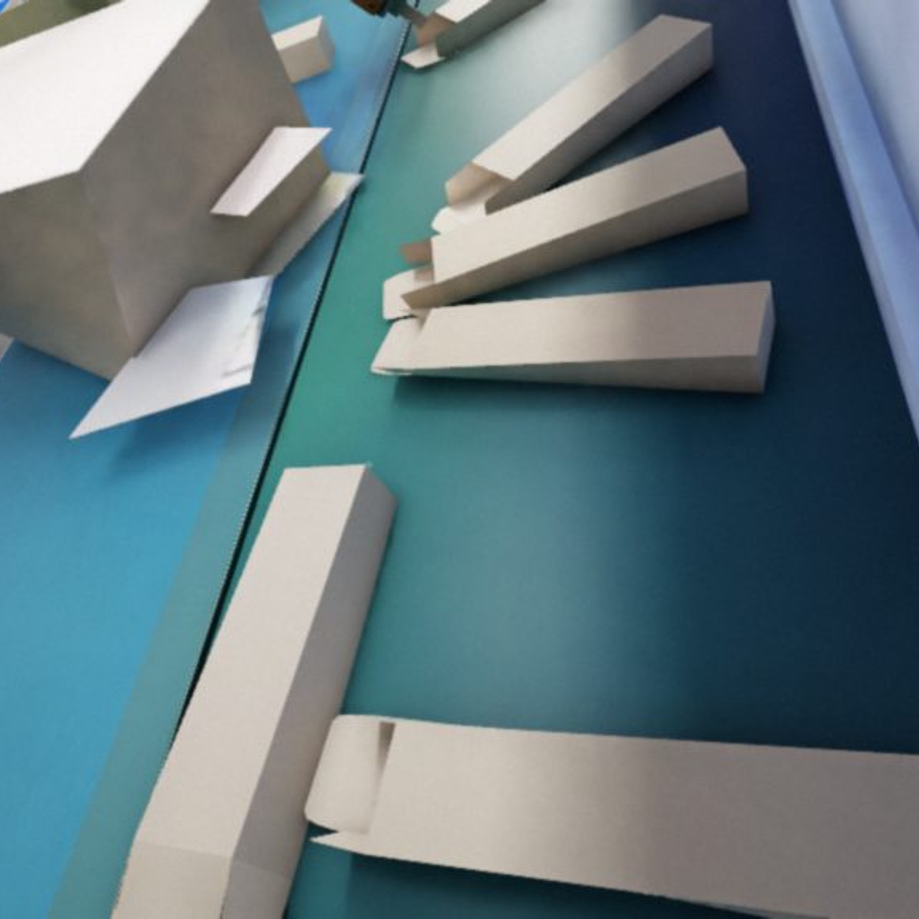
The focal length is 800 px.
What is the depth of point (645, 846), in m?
0.355
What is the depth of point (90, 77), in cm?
70.7
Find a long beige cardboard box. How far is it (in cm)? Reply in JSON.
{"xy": [308, 568], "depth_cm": 52.2}
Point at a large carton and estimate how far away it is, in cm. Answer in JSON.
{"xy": [67, 259], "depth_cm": 65.9}
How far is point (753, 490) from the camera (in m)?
0.496
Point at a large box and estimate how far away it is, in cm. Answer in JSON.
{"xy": [104, 55], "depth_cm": 73.5}
